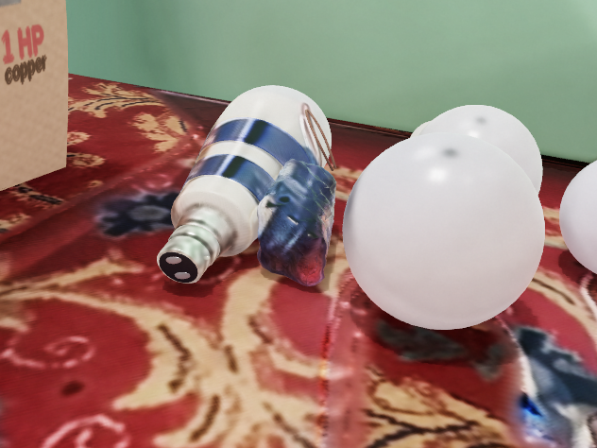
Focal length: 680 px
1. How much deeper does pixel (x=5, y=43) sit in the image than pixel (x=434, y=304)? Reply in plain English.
About 0.085 m.
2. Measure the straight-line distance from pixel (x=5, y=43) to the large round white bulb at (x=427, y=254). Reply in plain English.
The distance is about 0.240 m.
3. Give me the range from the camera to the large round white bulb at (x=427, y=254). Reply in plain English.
Roughly 0.249 m from the viewpoint.
